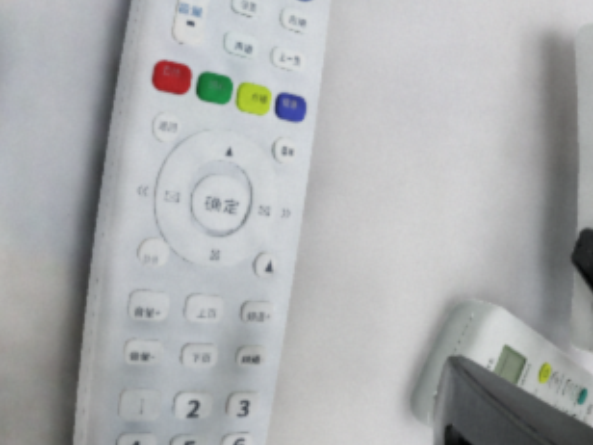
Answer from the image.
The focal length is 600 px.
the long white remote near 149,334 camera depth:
5 in
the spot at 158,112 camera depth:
5 in
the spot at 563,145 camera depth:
10 in
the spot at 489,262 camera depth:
9 in
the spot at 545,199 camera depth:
10 in
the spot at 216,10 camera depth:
5 in
